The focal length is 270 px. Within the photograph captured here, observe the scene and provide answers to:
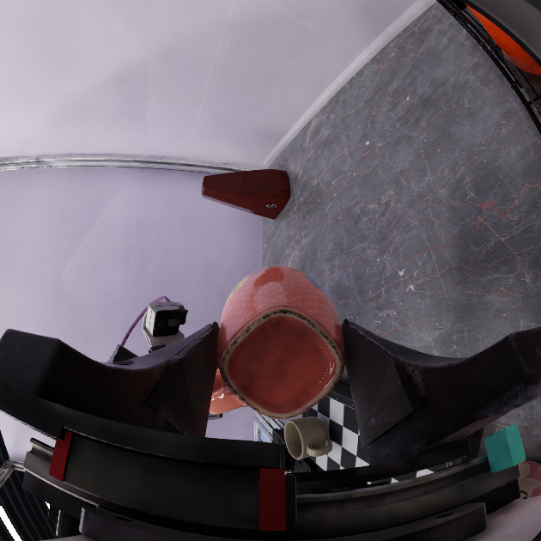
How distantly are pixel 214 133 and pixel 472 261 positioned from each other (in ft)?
2.15

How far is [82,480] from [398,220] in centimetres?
35.8

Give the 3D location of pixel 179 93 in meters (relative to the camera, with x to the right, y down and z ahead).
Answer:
(-0.195, -0.378, 0.469)

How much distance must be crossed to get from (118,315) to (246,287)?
689 mm

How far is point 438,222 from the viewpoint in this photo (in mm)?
255

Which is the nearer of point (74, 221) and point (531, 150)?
point (531, 150)

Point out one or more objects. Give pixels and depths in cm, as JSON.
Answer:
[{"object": "beige cup", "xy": [302, 434], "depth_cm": 33.5}, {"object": "salmon pink cup", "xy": [283, 365], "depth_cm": 11.4}, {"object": "brown pyramid metronome", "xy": [264, 198], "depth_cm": 60.8}, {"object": "black dish rack", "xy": [526, 102], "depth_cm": 11.9}]

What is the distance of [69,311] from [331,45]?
0.90m

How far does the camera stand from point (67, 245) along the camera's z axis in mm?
636

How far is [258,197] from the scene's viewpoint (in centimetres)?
60.5

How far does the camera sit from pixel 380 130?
33.2cm

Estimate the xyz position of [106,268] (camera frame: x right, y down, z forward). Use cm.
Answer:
(-47.0, -0.6, 68.1)

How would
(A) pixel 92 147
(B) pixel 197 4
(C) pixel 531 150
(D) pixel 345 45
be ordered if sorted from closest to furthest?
1. (C) pixel 531 150
2. (B) pixel 197 4
3. (D) pixel 345 45
4. (A) pixel 92 147

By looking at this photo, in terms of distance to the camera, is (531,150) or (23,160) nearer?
(531,150)

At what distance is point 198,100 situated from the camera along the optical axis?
0.50 metres

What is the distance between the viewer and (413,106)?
26.9 cm

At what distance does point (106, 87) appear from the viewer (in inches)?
15.82

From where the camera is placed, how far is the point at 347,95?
397 mm
